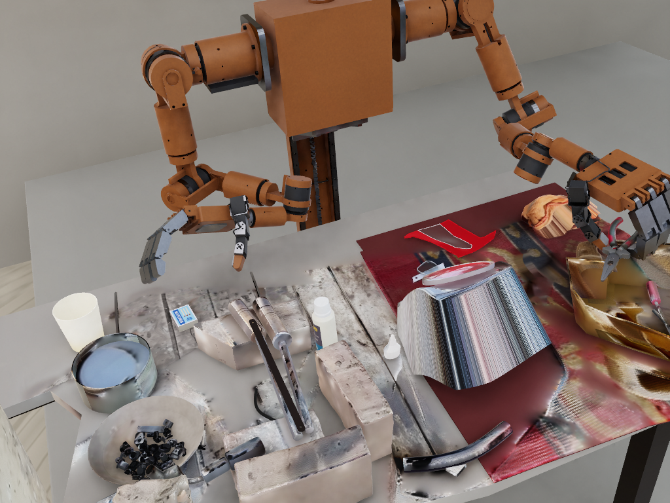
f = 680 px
Say which is more distant from the camera: the wooden handled iron at pixel (x=269, y=317) or the red plastic cover at pixel (x=466, y=245).
(A) the red plastic cover (B) the wooden handled iron
(A)
Tell me how far into the scene the shallow beige bowl at pixel (x=102, y=446) sits, measured from the camera.
(A) 0.81m (B) 0.51m (C) 0.32m (D) 1.29m
(D)
Answer this for the image: the brick at pixel (x=334, y=372) closer to the camera than point (x=373, y=112)?
(A) No (B) Yes
(B)
Please tell me the depth of point (x=320, y=14) as seen from the camera.
(A) 0.42m (B) 0.82m (C) 1.58m
(C)
Guess how far point (x=334, y=95) is from the lens.
(A) 1.71m (B) 2.62m
(A)
Hey, which is nearer the camera, point (x=192, y=65) or point (x=629, y=428)?
(A) point (x=192, y=65) (B) point (x=629, y=428)
(B)
